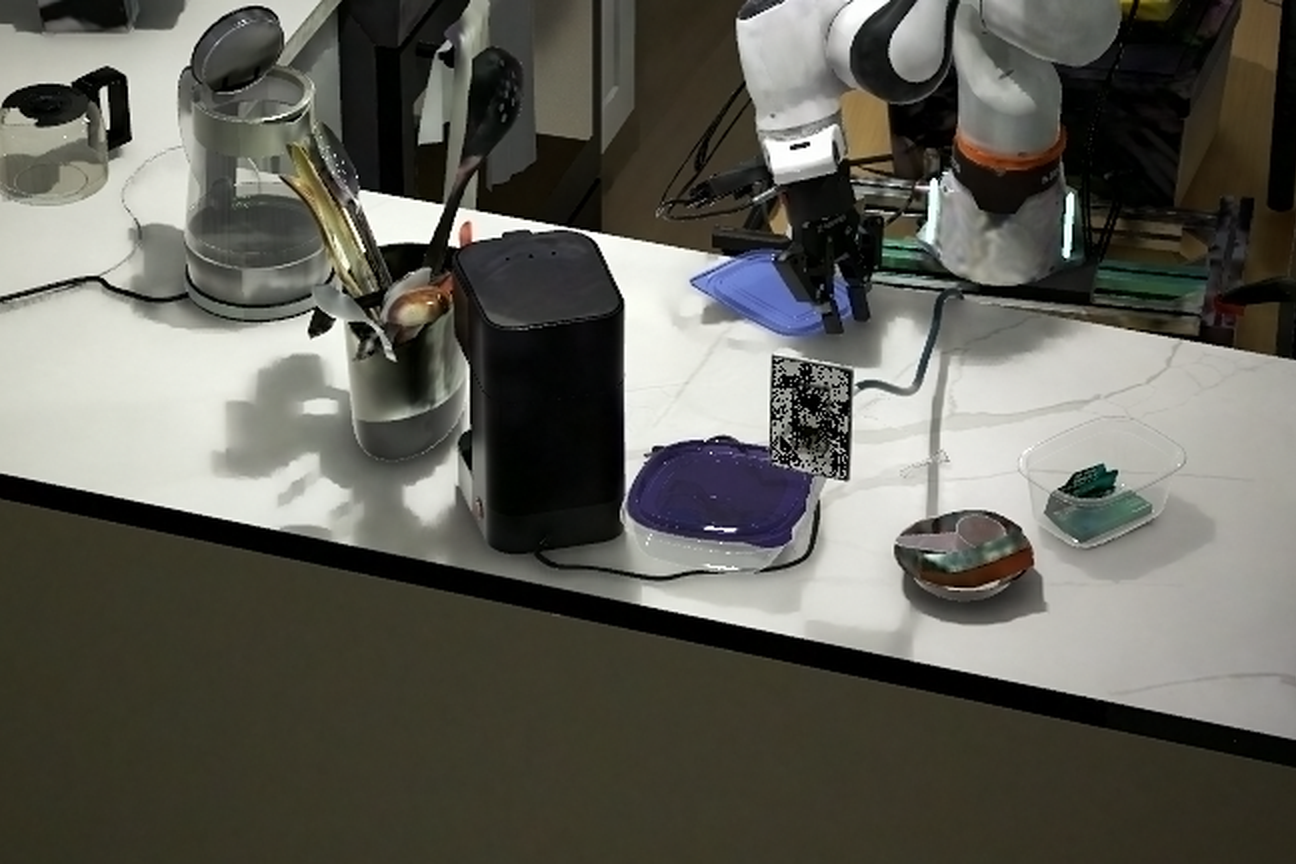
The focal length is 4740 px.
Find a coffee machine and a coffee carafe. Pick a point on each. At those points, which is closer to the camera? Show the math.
Coffee machine: at (565, 401), depth ≈ 444.4 cm
Coffee carafe: at (65, 139), depth ≈ 504.6 cm
Comparison: 444.4 < 504.6
Closer: coffee machine
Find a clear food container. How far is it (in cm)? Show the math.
Pixel: (1115, 449)
Opposite edges: (1032, 512), (1173, 441)
Size in pixels = √((1173 - 1032)² + (512 - 441)²) = 158 px
Real size ≈ 15.5 cm
Depth = focal length · real size / size in pixels = 4740 · 15.5 / 158 = 465.0 cm
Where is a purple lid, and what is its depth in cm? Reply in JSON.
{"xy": [671, 493], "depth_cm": 452.5}
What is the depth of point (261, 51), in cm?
482.7
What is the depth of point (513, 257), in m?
4.50
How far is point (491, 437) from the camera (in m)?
4.46
